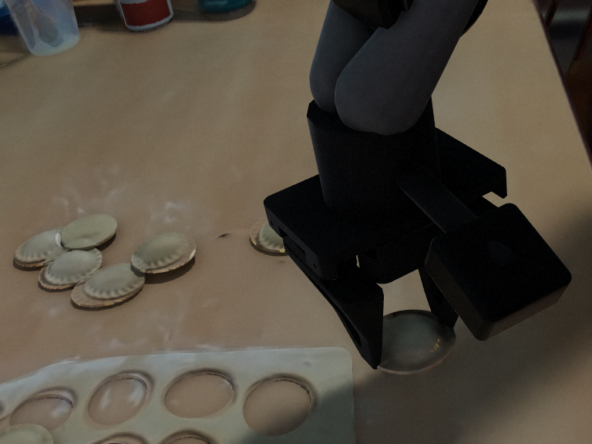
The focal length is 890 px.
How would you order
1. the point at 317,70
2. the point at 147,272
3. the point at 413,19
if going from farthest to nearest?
1. the point at 147,272
2. the point at 317,70
3. the point at 413,19

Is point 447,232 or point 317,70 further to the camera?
point 317,70

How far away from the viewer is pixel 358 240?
0.39 metres

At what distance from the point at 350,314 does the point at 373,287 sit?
0.054 ft

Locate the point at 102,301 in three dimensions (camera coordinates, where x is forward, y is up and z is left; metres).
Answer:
(0.623, -0.055, 0.136)

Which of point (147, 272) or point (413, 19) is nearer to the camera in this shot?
point (413, 19)

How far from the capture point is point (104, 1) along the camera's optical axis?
3.581 feet

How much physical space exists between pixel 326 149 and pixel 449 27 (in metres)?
0.08

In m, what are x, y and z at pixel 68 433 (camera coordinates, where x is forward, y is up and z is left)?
(0.523, -0.124, 0.134)

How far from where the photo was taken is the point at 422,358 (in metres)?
0.46

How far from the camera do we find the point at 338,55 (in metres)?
0.39

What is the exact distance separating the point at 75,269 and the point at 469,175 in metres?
0.34

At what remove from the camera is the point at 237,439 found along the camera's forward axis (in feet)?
1.62

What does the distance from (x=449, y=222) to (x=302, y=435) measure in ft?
0.59

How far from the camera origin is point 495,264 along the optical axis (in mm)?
345

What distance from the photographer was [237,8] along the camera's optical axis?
1.07 metres

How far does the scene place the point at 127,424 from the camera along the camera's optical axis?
520 mm
